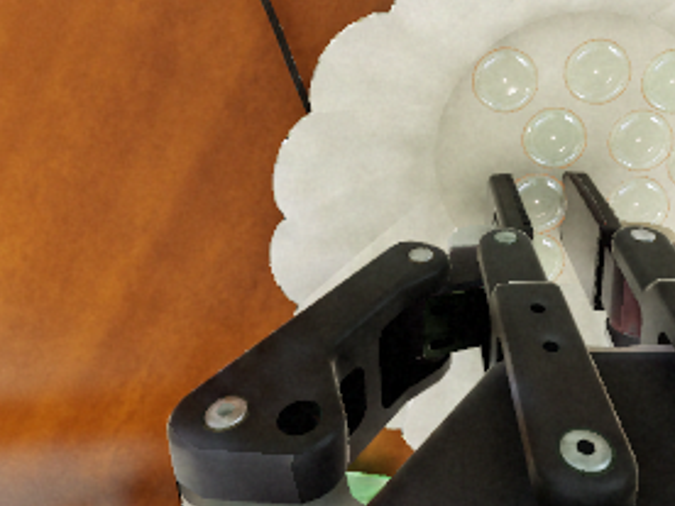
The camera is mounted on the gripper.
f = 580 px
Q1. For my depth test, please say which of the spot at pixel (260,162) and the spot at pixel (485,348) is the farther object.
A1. the spot at pixel (260,162)

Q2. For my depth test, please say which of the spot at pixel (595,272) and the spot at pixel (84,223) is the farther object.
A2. the spot at pixel (84,223)

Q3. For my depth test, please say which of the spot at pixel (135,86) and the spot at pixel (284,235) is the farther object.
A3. the spot at pixel (135,86)

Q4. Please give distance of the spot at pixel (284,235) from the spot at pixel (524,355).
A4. 66 mm

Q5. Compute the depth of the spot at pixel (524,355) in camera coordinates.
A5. 82 mm

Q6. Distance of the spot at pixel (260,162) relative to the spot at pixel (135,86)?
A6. 40 mm

